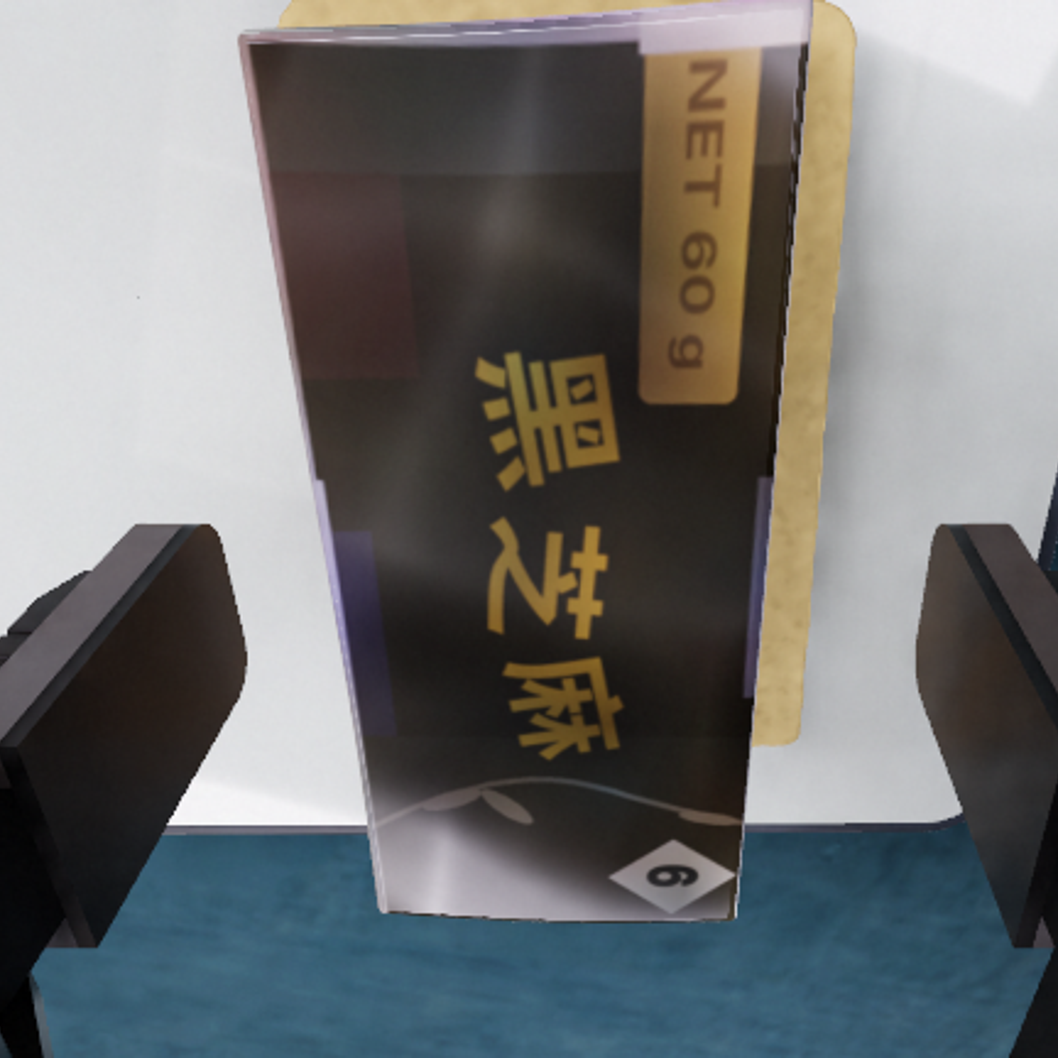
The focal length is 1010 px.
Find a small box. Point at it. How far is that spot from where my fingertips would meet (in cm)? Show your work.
Where the fingertips would meet: pixel (580, 582), depth ≈ 11.4 cm
Small box: pixel (451, 197), depth ≈ 8.9 cm
Forward = object depth - fingertip depth = 8.9 - 11.4 = -2.5 cm
Right of the fingertips ≈ -1.0 cm
Down from the fingertips ≈ -3.6 cm
Straight-line distance = sqrt(forward^2 + right^2 + down^2) = sqrt((-2.5)^2 + (-1.0)^2 + (-3.6)^2) = 4.5 cm
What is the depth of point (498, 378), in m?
0.10
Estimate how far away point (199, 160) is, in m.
0.15
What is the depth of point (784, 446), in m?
0.14
